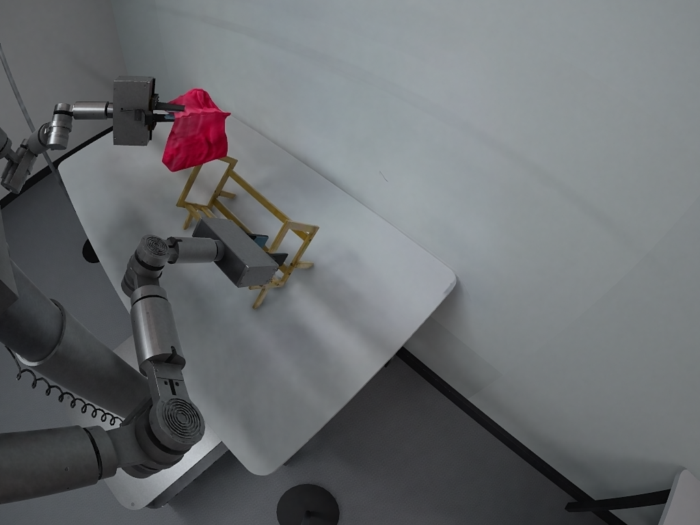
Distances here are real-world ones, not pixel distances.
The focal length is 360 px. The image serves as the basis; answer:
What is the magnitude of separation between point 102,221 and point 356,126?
3.093 feet

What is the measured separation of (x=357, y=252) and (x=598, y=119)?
752 mm

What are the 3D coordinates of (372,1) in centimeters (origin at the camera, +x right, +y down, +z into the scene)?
(5.3, -62.4, 69.0)

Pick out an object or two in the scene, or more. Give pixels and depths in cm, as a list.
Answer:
- wooden rack (215, 202): 108.6 cm
- towel (195, 126): 68.3 cm

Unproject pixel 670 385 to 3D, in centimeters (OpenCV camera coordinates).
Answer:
(87.9, 33.9, 65.1)

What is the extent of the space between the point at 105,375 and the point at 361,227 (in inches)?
33.84

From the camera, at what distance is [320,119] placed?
109.0 cm

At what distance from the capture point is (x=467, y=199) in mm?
877

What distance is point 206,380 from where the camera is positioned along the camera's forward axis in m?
0.802

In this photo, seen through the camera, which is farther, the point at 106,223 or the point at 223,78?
the point at 223,78

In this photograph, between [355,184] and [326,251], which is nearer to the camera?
[326,251]

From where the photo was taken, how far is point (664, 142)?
0.437 m

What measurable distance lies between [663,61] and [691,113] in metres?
0.101

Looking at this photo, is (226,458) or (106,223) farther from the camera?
(226,458)

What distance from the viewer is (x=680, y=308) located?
55.5 cm

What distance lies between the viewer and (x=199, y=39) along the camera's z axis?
127.8cm

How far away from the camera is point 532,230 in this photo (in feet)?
2.566

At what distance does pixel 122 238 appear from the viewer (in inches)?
40.28
